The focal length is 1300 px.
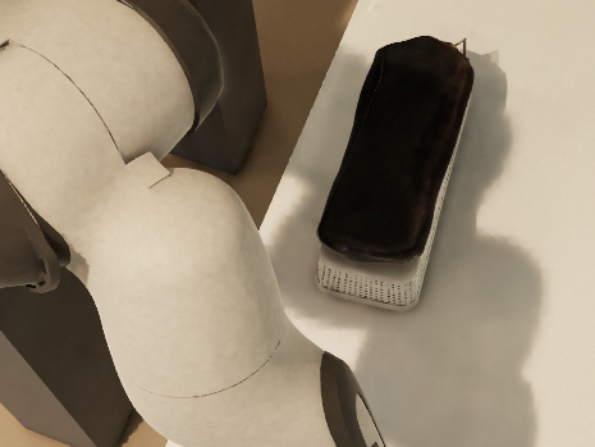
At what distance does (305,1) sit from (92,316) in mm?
815

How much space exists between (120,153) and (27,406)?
1.104 metres

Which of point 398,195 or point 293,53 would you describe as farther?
point 293,53

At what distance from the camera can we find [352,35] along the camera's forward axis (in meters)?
1.321

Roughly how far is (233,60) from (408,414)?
844mm

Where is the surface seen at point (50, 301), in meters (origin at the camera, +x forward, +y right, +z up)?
(1.481, -0.282, -0.089)

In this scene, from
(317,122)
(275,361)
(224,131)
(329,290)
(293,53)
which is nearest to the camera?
(275,361)

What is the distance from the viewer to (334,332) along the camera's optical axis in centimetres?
119.9

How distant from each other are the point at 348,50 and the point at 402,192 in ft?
0.782

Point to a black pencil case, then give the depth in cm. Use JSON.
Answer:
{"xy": [385, 127], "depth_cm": 115.7}

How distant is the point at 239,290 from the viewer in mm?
732

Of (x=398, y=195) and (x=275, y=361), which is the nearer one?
(x=275, y=361)

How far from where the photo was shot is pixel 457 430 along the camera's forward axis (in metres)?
1.157

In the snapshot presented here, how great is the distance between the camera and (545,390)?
116.7 centimetres

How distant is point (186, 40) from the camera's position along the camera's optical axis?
0.753 m

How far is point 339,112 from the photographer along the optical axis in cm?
128.8

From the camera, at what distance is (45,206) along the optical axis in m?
0.699

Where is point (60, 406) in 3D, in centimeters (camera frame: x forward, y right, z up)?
(165.4, -30.3, -23.4)
